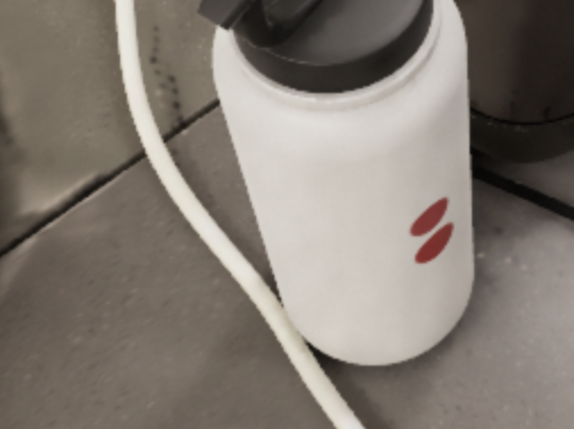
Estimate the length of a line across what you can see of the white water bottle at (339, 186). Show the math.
True size ≈ 8.5 cm
Edges: (254, 209), (469, 151)
Size in pixels = √((469 - 254)² + (209 - 151)²) = 223 px
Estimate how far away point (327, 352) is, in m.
0.626
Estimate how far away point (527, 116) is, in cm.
64.6
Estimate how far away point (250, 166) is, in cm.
50.6
